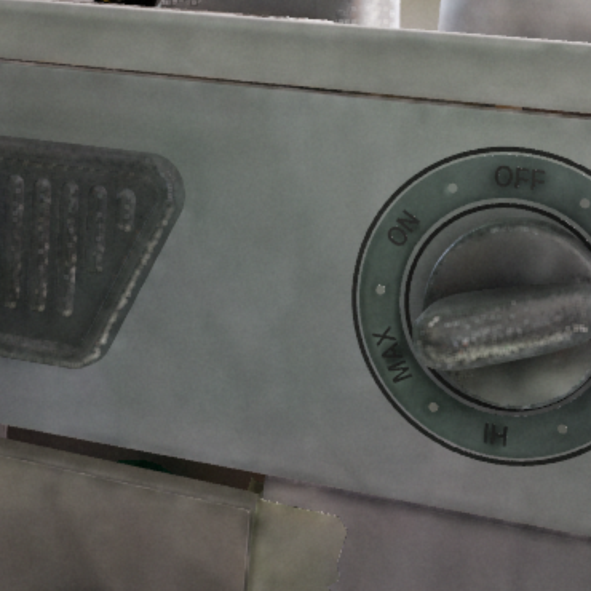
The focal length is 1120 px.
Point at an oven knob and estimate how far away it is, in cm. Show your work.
Pixel: (507, 328)
Edge pixels: (475, 397), (560, 227)
Size in pixels = sqrt((560 - 475)^2 + (397 - 227)^2) = 190 px
Real size: about 3.4 cm
Depth = focal length * real size / size in pixels = 1120 * 3.4 / 190 = 20.0 cm
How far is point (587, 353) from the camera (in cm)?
19.5
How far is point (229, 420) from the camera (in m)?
0.223
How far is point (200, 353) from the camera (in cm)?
22.3
